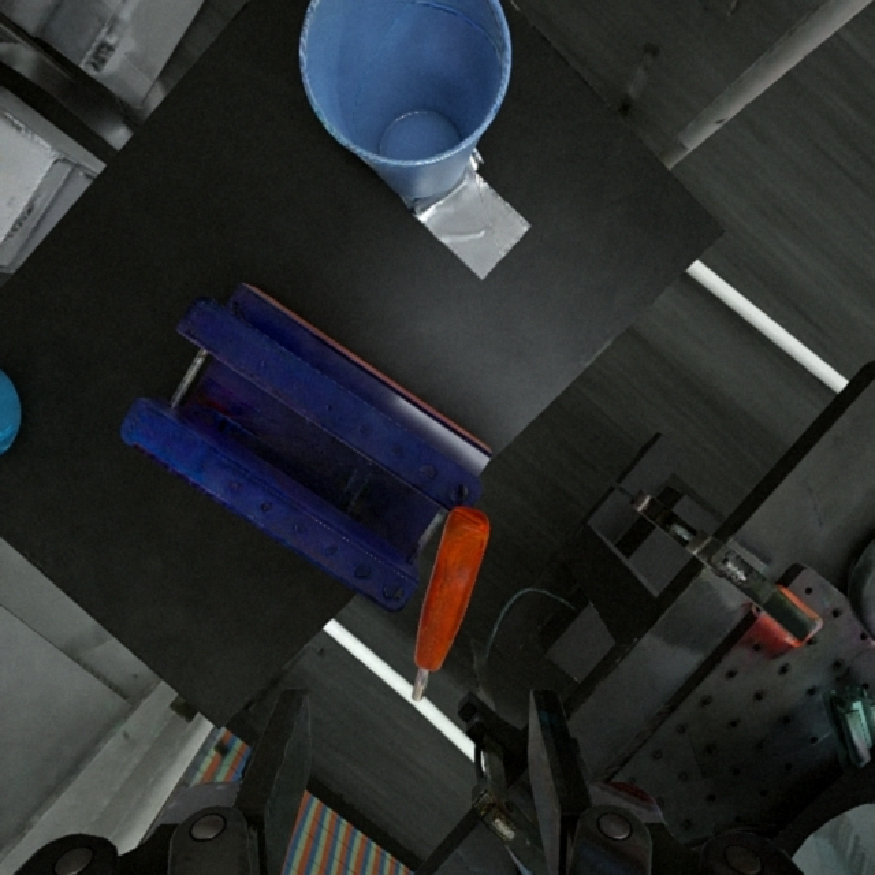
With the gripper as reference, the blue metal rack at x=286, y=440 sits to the left.
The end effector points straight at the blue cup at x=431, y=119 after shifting 1 mm to the right and 221 mm up.
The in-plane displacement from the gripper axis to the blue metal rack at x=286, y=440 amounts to 99 mm to the left and 15 mm up.
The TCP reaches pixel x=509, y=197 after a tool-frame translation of 51 mm to the right, 175 mm up and 285 mm forward.
